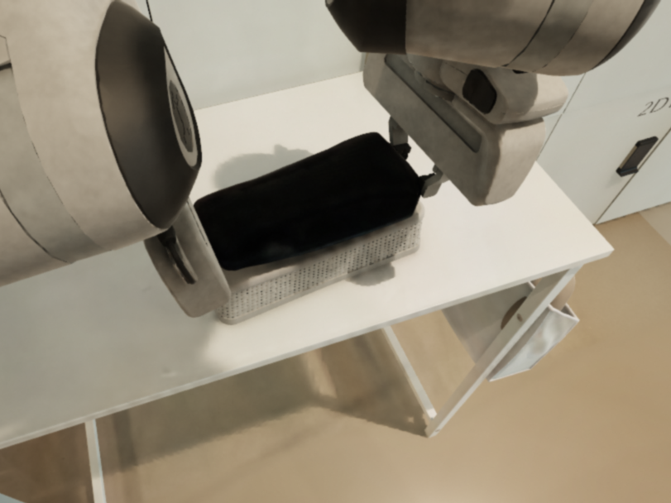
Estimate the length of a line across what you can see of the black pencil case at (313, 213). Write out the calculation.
Physical span ~ 9.1 cm
Edge pixels: (294, 162), (327, 247)
Span in the image = sqrt((327 - 294)**2 + (247 - 162)**2) = 91 px
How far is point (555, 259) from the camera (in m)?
0.556
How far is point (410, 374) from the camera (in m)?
1.210
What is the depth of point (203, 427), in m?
1.219
